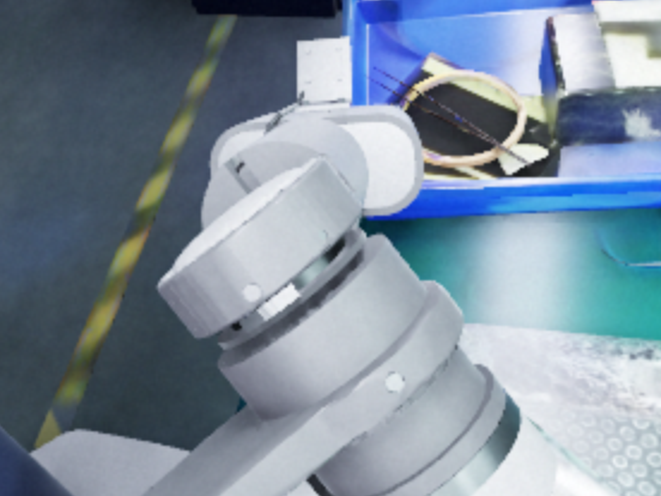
Q: I want to know how far the rectangular box at x=635, y=39 is from the camera. Use cm.
A: The rectangular box at x=635, y=39 appears at a camera distance of 53 cm.
Q: At what distance from the camera does the spot at pixel x=456, y=27 appear (cm)?
A: The spot at pixel x=456, y=27 appears at a camera distance of 64 cm.
Q: For this image, determine the depth of the spot at pixel x=135, y=207. Use cm.
A: From the viewpoint of this photo, the spot at pixel x=135, y=207 is 158 cm away.
Q: Of the two, the spot at pixel x=123, y=485 and the spot at pixel x=204, y=166, which one is farther back?
A: From the camera's viewpoint, the farther of the spot at pixel x=123, y=485 and the spot at pixel x=204, y=166 is the spot at pixel x=204, y=166.
Q: Let me know the depth of the spot at pixel x=410, y=422. Use cm.
A: The spot at pixel x=410, y=422 appears at a camera distance of 20 cm.
Q: Find the depth of the spot at pixel x=346, y=406. Use cm.
A: From the viewpoint of this photo, the spot at pixel x=346, y=406 is 19 cm away.
Q: Find out if the spot at pixel x=518, y=291 is farther than 25 cm from the camera
Yes or no?
A: Yes.
Q: Next, the distance between the rectangular box at x=635, y=39 and the spot at pixel x=135, y=207. Use cm.
A: The 3D distance between the rectangular box at x=635, y=39 and the spot at pixel x=135, y=207 comes to 119 cm.
